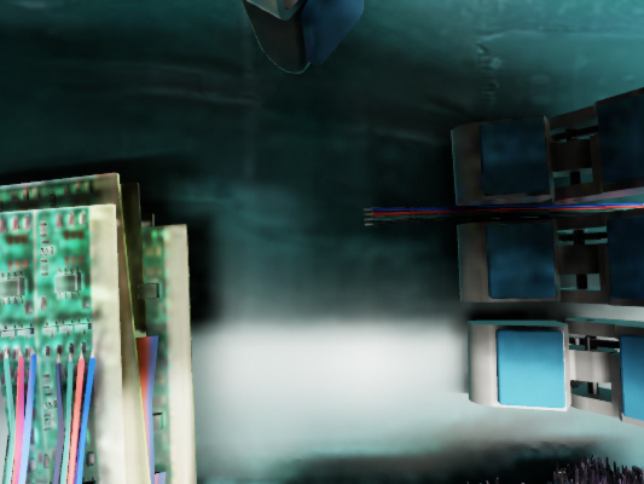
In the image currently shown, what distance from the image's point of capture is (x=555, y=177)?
14.5 cm

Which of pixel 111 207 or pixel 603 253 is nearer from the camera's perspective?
pixel 111 207

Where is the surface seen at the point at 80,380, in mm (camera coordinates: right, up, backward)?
(-50, -29, -93)

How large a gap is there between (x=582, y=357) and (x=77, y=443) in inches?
5.29

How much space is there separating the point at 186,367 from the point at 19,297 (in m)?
0.040

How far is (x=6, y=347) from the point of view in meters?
0.096

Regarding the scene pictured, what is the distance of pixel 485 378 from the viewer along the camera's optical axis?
0.433ft

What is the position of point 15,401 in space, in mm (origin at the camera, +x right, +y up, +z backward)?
(-64, -33, -95)

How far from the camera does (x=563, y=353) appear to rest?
125mm

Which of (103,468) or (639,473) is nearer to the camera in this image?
(103,468)

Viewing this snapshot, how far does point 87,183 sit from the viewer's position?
0.107 meters

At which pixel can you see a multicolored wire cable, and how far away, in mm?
(520, 212), 145 mm

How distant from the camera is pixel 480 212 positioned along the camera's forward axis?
14.6 centimetres

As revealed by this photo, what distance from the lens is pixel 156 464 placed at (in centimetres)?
11.1

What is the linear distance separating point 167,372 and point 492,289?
9.3cm

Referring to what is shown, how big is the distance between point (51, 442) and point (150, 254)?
0.046m

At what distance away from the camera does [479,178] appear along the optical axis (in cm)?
13.4
